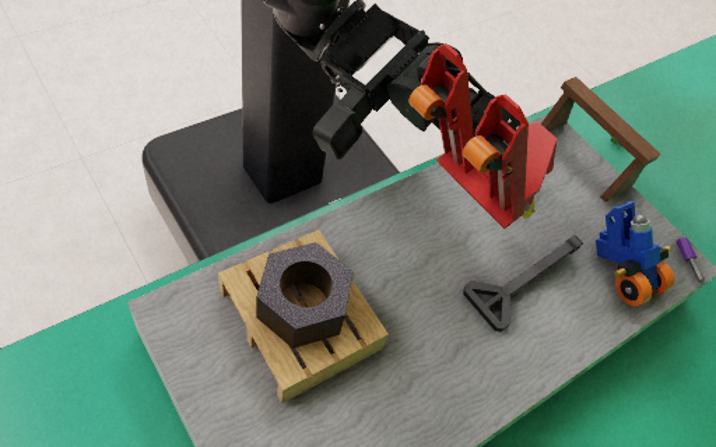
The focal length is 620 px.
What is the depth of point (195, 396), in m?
0.60
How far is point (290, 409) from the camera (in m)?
0.61
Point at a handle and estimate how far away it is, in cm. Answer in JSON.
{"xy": [512, 287], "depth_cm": 70.4}
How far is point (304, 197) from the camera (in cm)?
154.5
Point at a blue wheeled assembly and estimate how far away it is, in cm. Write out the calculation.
Location: (632, 243)
Edges: (611, 209), (657, 294)
Size in the image = sqrt((657 - 611)^2 + (294 - 209)^2) = 97 px
Physical size ≈ 11.8 cm
Depth = focal length * physical size / size in the image = 620 * 11.8 / 97 = 75.4 cm
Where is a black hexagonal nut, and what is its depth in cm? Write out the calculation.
Location: (320, 271)
Edges: (290, 346), (316, 243)
Size in the image = sqrt((316 - 290)^2 + (346 - 243)^2) = 106 px
Physical size ≈ 10.4 cm
Depth = focal length * physical size / size in the image = 620 * 10.4 / 106 = 60.8 cm
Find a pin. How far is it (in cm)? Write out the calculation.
Location: (684, 250)
Edges: (681, 238), (702, 282)
Size in the image = sqrt((702 - 681)^2 + (282 - 238)^2) = 49 px
Physical size ≈ 5.9 cm
Depth = focal length * physical size / size in the image = 620 * 5.9 / 49 = 74.7 cm
